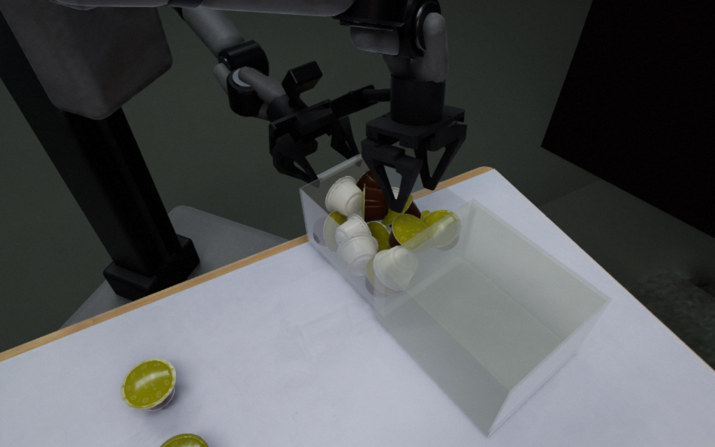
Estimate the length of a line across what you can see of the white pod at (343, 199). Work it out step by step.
Physical size: about 5.3 cm
Endpoints: (340, 213), (350, 176)
Size in the image = sqrt((350 - 340)^2 + (213 - 176)^2) = 38 px
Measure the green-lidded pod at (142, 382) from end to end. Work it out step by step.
Physical size: about 5.7 cm
Endpoints: (122, 379), (174, 387)
Size in the image = sqrt((174 - 122)^2 + (387 - 379)^2) = 53 px
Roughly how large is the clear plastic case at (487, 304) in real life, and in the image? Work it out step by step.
Physical size: about 20.0 cm
Endpoints: (419, 233), (554, 373)
Size in the image = sqrt((554 - 419)^2 + (373 - 233)^2) = 194 px
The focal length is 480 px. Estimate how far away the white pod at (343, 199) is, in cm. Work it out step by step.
Distance from the camera = focal length * physical size / size in the image = 480 * 5.3 / 38 = 66.9 cm
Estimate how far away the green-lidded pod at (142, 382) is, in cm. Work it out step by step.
Distance from the camera = focal length * physical size / size in the image = 480 * 5.7 / 53 = 51.6 cm
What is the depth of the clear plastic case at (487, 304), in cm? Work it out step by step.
Distance from the camera = focal length * physical size / size in the image = 480 * 20.0 / 194 = 49.5 cm
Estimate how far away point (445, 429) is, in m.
0.507
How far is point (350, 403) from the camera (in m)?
0.527
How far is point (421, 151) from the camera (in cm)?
58.0
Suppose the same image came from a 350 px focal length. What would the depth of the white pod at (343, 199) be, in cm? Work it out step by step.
Distance from the camera = focal length * physical size / size in the image = 350 * 5.3 / 38 = 48.8 cm
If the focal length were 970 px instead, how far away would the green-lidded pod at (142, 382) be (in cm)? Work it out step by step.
Distance from the camera = focal length * physical size / size in the image = 970 * 5.7 / 53 = 104.3 cm
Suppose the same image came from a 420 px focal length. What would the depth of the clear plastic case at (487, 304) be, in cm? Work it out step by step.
Distance from the camera = focal length * physical size / size in the image = 420 * 20.0 / 194 = 43.3 cm
